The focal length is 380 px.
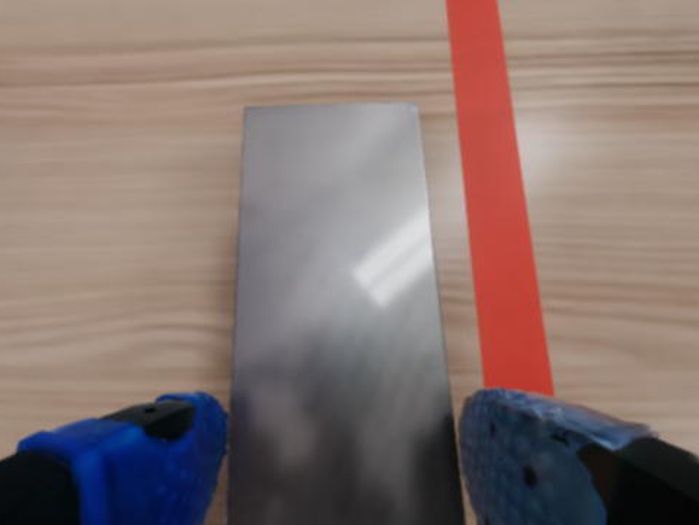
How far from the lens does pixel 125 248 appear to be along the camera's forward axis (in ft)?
0.401

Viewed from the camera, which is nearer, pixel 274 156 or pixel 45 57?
pixel 274 156

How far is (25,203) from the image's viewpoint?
0.412 feet

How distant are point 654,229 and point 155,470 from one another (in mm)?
153

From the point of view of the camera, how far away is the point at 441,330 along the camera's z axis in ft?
0.261

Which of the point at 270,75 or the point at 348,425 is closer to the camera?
the point at 348,425

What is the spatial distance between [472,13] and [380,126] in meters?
0.095

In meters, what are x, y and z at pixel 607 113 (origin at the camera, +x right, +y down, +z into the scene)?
(0.092, -0.053, 0.140)

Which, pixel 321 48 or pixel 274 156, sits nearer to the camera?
pixel 274 156

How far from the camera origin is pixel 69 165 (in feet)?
0.426

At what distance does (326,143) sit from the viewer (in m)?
0.092

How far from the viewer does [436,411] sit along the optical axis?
0.075 meters

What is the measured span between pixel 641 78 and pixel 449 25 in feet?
0.238

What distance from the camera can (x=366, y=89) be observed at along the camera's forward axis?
0.141 meters

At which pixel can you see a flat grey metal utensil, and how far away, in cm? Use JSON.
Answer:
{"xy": [337, 422], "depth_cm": 7.3}

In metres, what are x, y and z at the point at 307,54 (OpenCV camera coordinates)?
(-0.016, -0.079, 0.145)

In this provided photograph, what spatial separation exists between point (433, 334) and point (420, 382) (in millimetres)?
10

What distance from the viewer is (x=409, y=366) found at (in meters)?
0.077
